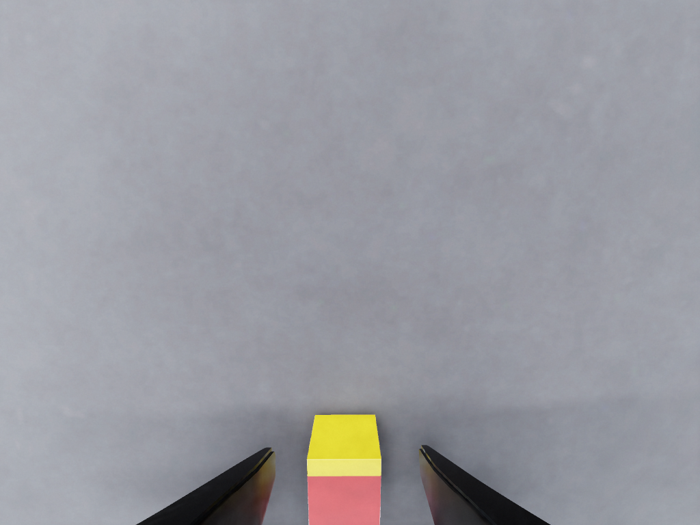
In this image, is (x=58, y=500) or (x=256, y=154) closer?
(x=256, y=154)

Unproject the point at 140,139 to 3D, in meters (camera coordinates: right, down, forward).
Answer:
(-0.076, -0.045, 0.082)

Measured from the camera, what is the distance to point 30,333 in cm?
9.3

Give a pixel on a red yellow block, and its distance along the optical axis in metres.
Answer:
(337, 494), 0.080 metres

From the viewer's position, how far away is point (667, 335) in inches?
3.69

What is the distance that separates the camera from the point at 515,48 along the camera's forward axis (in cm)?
7.9

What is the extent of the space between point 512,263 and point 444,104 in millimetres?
65

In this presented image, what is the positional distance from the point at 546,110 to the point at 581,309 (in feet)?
0.257

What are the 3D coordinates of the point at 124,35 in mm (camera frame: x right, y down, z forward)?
(-78, -78, 78)

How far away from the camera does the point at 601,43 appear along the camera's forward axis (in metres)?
0.079

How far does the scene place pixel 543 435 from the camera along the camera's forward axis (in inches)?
3.94

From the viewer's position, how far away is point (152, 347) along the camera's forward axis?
0.308ft

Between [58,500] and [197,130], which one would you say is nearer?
[197,130]

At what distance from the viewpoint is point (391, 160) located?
8.4 cm

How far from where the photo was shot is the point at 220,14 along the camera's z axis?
0.077 metres

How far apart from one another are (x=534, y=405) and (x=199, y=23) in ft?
0.642

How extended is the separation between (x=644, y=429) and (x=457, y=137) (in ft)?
0.496
